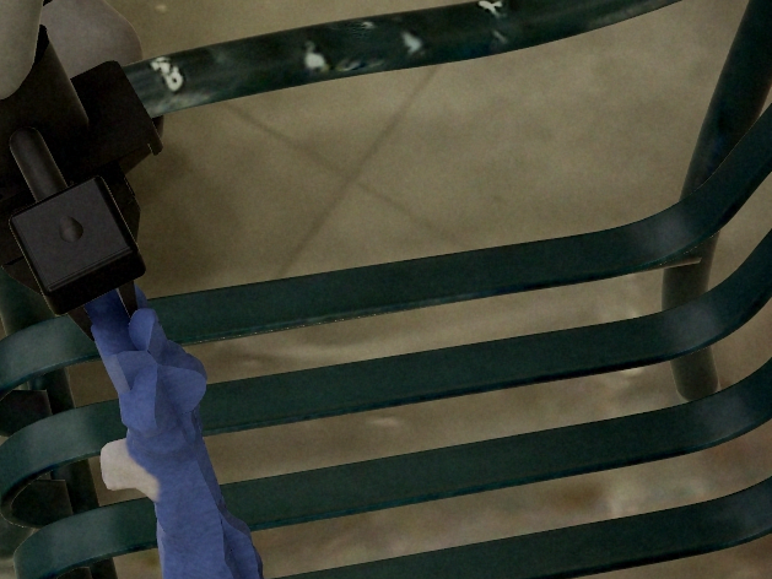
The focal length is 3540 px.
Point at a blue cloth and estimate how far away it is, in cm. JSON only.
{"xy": [174, 431], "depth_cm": 154.6}
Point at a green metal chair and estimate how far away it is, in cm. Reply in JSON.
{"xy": [717, 310], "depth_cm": 212.4}
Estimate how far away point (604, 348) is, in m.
2.127
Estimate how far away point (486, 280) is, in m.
2.137
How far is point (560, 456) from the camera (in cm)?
208.7
